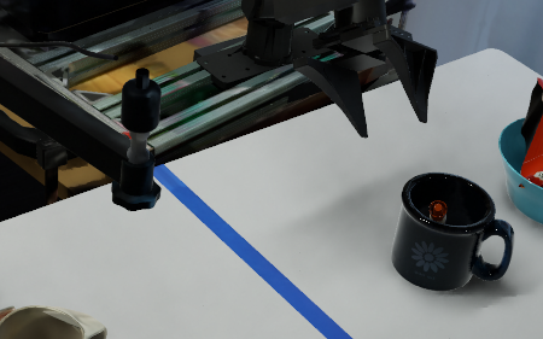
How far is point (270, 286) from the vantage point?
1242mm

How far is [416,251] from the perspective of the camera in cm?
124.4

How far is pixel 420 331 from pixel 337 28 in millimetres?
334

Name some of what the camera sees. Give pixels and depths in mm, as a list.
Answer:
- dark mug [447, 268]: 1244 mm

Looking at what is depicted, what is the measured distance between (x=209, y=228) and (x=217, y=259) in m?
0.054

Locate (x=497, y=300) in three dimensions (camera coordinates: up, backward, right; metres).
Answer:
(-0.146, -1.266, 0.251)

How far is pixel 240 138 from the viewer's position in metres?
1.459

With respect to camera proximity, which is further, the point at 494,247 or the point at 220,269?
the point at 494,247

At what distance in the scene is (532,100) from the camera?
1.399m

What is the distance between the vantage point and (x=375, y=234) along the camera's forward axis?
4.380ft

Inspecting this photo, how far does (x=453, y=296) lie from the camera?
1264 millimetres

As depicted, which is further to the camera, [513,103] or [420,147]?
[513,103]

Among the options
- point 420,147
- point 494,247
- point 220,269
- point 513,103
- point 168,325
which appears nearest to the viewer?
point 168,325

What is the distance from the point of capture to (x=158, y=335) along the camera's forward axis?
1162mm

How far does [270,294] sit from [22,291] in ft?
0.844

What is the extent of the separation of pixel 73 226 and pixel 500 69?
0.714m

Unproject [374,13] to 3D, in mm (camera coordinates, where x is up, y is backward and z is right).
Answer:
(167, -1238, 111)

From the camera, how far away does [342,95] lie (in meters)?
1.276
